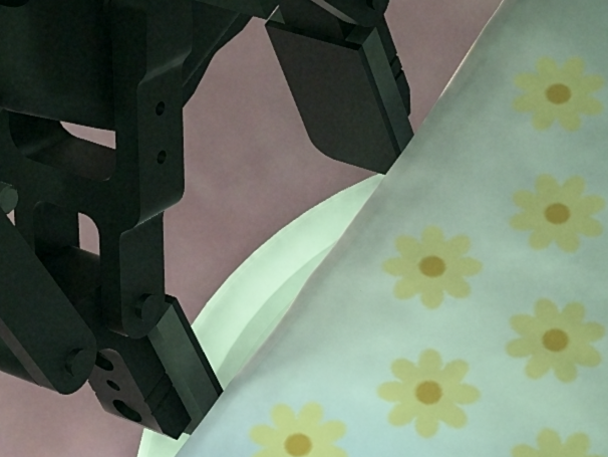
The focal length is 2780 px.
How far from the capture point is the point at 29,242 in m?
0.489

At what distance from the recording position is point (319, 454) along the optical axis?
0.478 meters

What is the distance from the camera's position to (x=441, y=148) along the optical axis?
1.680 ft

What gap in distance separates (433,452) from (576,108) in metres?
0.076

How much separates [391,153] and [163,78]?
9.1 cm

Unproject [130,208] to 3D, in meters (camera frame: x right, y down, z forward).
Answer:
(-0.029, -0.003, 0.470)

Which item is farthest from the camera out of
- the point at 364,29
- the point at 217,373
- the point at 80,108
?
the point at 217,373

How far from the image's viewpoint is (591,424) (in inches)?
18.80

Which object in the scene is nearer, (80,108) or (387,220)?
(80,108)

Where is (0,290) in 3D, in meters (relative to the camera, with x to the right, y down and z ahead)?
(-0.049, 0.010, 0.452)

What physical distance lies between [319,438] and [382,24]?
0.095m

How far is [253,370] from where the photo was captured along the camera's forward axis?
0.490 m

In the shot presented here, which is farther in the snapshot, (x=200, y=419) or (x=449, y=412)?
(x=200, y=419)

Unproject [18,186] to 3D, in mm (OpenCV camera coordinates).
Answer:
(-50, -7, 485)

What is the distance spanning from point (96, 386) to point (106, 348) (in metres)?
0.023

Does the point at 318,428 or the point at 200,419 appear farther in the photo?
the point at 200,419

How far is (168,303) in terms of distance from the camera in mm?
495

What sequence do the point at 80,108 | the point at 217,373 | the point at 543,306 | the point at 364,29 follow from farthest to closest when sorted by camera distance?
the point at 217,373 > the point at 364,29 > the point at 543,306 > the point at 80,108

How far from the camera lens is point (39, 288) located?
1.510 feet

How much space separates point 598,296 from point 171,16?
9.4cm

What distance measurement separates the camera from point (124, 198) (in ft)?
1.543

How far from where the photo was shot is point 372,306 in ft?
1.620

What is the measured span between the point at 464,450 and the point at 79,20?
9.9 cm
